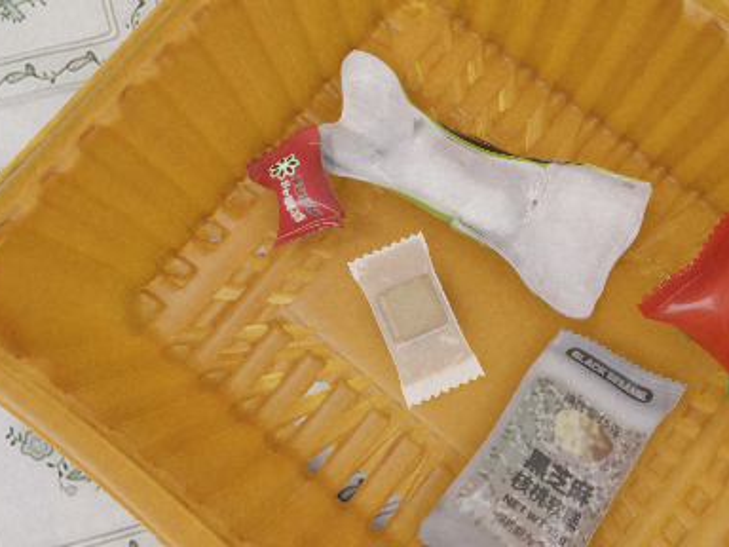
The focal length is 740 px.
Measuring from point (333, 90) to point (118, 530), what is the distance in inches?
6.70

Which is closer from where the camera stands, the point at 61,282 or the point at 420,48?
the point at 61,282

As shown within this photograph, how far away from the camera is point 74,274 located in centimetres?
23.8

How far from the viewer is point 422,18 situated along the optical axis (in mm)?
272

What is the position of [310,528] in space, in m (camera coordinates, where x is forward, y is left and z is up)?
(0.220, 0.016, -0.076)

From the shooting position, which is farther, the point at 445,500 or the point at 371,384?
the point at 371,384

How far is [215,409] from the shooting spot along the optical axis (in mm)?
241

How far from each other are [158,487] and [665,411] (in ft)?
0.500

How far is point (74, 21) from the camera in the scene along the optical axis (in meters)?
0.279

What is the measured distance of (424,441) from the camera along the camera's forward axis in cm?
24.8

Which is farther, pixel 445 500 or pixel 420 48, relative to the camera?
pixel 420 48

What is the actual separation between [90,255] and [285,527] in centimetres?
10.4

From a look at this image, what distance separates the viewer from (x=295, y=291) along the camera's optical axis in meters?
0.260

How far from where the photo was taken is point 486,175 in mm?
236

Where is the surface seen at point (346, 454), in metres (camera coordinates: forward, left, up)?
(0.248, 0.006, -0.061)

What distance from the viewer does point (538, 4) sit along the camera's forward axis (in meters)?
0.239

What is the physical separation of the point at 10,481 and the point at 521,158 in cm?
20.2

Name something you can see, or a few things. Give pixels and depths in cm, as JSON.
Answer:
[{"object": "red candy", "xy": [297, 169], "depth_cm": 24.5}, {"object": "silver snack pouch", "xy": [574, 261], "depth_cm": 24.4}, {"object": "red snack pack", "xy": [722, 287], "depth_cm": 20.6}, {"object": "clear wrapped beige candy", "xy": [386, 272], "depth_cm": 24.4}, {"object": "gray black sesame packet", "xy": [589, 449], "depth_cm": 22.3}]
